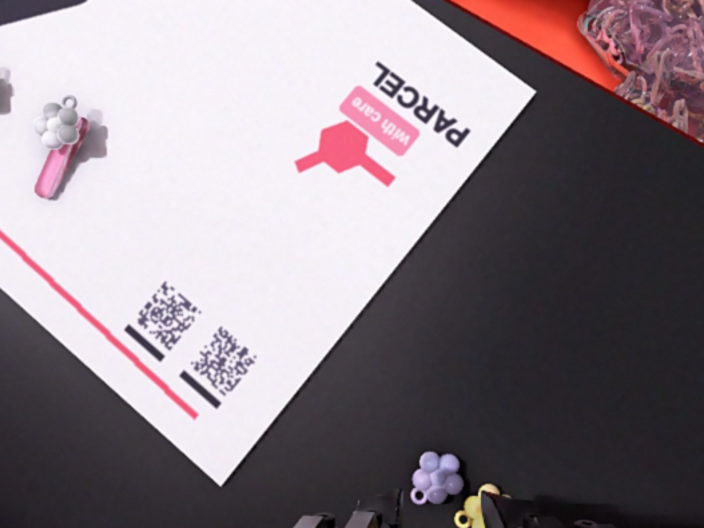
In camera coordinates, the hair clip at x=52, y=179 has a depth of 28.9 centimetres.
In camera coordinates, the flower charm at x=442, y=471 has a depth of 26.2 centimetres.
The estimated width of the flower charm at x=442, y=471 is 2.1 centimetres.
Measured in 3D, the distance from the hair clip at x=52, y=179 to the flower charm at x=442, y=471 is 23.2 centimetres.
